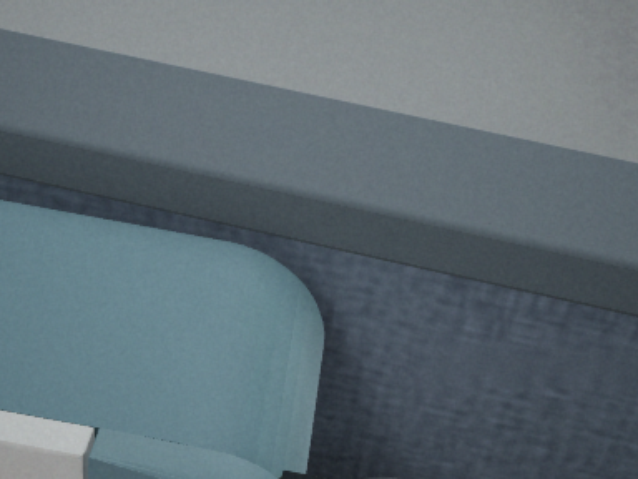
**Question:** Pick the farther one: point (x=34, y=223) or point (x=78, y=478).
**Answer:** Point (x=34, y=223).

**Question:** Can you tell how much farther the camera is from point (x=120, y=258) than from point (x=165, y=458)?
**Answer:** 5.4 cm.

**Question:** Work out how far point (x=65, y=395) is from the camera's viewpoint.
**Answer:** 35.7 cm.

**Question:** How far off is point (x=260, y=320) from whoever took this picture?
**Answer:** 39.2 cm.

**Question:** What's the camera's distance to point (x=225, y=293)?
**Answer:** 39.4 cm.

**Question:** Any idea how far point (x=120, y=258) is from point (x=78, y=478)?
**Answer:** 7.9 cm.

